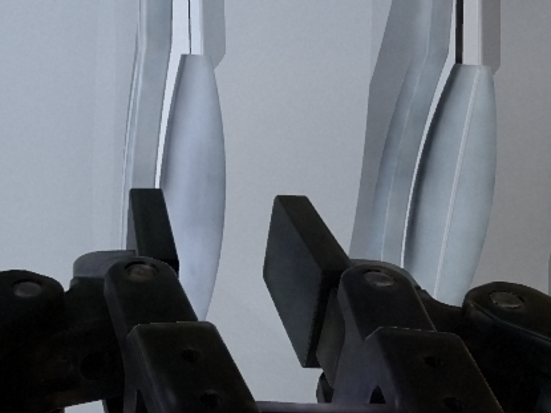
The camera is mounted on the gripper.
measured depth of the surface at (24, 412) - 115mm
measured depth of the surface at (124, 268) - 121mm
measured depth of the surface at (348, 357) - 122mm
